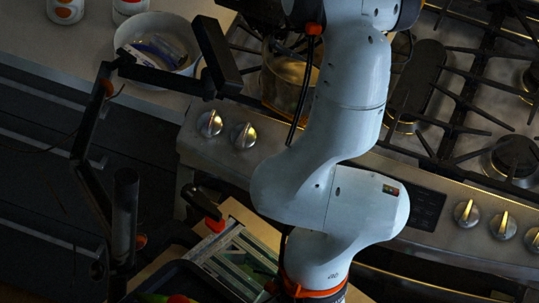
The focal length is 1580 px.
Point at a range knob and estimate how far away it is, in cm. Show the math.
Pixel: (207, 123)
Endpoints: (204, 112), (216, 136)
Apparent size = sqrt((216 - 204)^2 + (136 - 112)^2) = 27 px
Actual size ≈ 5.2 cm
Depth = focal length * actual size / apparent size = 1580 * 5.2 / 27 = 304.3 cm
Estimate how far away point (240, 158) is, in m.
3.039
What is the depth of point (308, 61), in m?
2.368
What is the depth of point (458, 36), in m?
3.348
